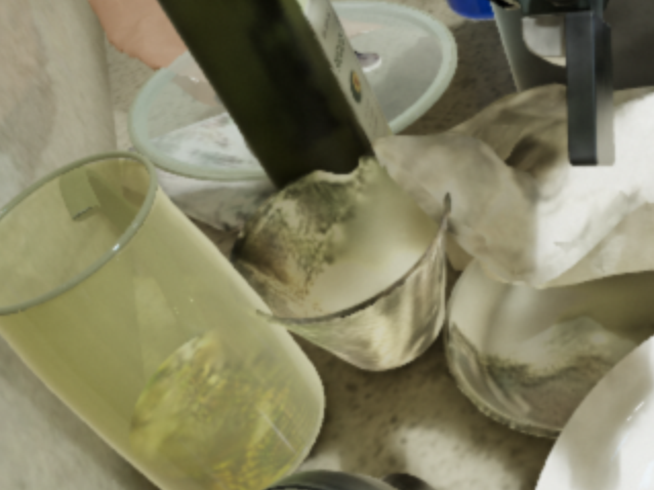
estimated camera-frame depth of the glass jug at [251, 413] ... 37.4 cm
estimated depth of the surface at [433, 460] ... 38.0 cm
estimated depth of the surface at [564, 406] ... 36.5 cm
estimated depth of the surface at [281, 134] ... 42.2 cm
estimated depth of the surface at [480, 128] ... 42.0 cm
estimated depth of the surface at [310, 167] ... 43.5 cm
